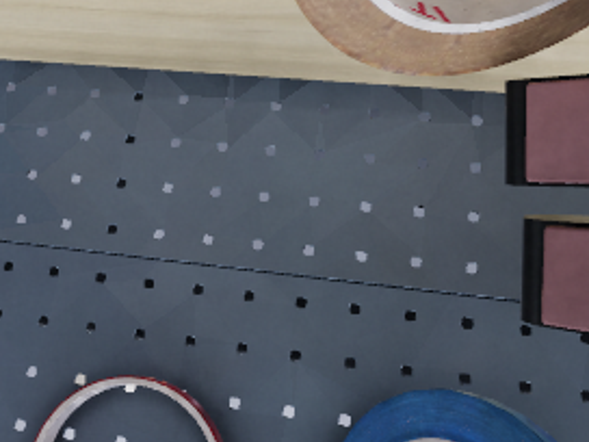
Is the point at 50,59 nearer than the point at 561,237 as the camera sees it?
No

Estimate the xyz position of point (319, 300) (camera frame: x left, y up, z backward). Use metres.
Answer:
(-0.011, -0.037, -0.327)

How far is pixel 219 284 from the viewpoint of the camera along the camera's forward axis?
331mm

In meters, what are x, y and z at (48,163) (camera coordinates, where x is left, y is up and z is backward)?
(0.131, 0.031, -0.352)

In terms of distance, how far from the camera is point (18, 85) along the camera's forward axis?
0.366m

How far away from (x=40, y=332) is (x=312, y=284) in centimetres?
13.6

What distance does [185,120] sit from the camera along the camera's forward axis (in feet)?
1.170

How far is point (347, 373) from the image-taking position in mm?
317

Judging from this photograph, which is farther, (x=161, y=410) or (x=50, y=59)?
(x=50, y=59)

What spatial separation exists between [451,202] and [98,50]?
0.193 m

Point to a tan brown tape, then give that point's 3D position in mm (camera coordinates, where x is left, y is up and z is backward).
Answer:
(375, 18), at (-18, 46, -157)

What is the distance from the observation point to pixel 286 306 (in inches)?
12.86

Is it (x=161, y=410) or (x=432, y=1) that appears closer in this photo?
(x=432, y=1)

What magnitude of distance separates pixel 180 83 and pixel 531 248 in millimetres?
237

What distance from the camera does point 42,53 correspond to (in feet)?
1.154

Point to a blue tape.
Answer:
[382, 436]

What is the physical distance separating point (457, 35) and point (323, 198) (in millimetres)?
178

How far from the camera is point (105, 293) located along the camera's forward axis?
33.1 centimetres

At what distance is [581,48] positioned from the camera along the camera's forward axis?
305mm
